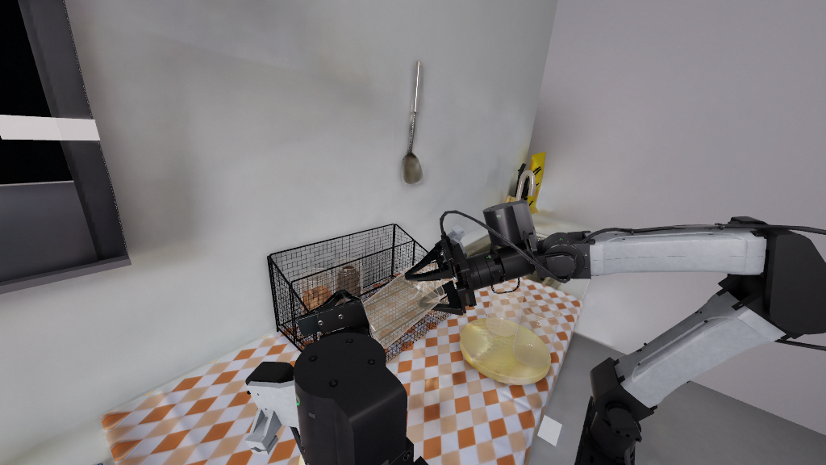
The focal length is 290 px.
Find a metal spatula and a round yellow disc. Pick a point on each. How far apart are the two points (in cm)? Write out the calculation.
Metal spatula: at (413, 162), depth ≈ 101.3 cm
Round yellow disc: at (489, 362), depth ≈ 66.1 cm
Offset in the image plane ≈ 57.3 cm
Depth offset = 101.3 - 66.1 = 35.2 cm
Total distance = sqrt(offset in the image plane^2 + depth offset^2) = sqrt(57.3^2 + 35.2^2) = 67.2 cm
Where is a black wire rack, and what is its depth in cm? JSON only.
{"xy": [270, 270], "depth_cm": 67.7}
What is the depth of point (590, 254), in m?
0.41
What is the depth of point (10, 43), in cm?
29.4
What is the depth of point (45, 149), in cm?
33.3
